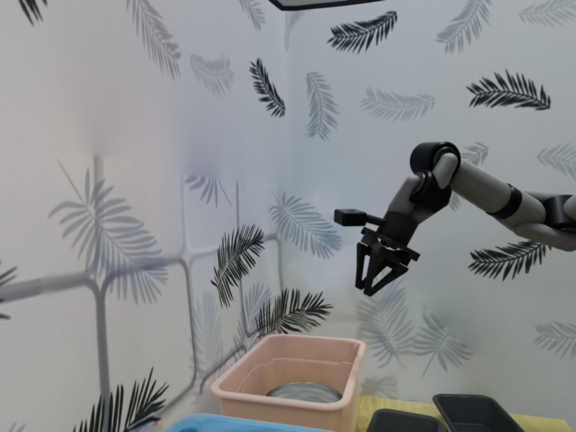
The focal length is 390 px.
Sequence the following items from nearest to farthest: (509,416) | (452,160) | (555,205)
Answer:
(452,160), (555,205), (509,416)

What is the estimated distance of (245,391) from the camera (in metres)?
0.700

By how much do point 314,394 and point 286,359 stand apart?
100mm

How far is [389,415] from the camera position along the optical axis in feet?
2.515

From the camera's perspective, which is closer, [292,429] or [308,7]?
[292,429]

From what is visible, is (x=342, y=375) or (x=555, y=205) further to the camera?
(x=342, y=375)

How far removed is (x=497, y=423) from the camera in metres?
0.772

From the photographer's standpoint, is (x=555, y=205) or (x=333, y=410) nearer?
(x=333, y=410)

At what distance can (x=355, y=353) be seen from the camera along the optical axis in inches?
32.27

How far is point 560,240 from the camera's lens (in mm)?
682

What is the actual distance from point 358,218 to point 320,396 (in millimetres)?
397

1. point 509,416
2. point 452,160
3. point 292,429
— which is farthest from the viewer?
point 509,416

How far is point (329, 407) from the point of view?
1.762 ft

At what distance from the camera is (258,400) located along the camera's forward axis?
562mm

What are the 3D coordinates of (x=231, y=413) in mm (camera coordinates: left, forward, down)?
(86, 589, 298)

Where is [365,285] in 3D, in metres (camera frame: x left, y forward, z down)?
(-0.129, 0.652, 0.115)

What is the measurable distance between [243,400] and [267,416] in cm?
4.3

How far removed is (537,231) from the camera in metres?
0.689

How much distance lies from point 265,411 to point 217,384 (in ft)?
0.297

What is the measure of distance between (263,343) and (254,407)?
0.783 ft

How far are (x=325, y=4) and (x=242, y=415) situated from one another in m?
0.899

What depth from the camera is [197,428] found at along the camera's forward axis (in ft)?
1.610

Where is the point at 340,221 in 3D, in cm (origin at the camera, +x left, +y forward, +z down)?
(-8.4, 63.0, 0.8)
